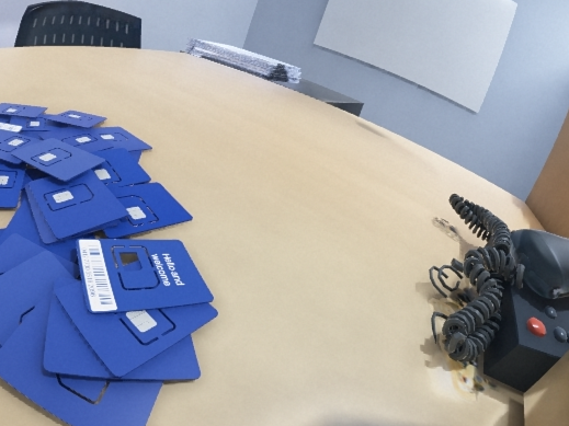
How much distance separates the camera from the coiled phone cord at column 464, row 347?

Approx. 133 mm

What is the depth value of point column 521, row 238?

Approx. 181 mm

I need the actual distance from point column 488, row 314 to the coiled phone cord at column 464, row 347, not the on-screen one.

Approx. 27 mm

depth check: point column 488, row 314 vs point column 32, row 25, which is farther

Point column 32, row 25

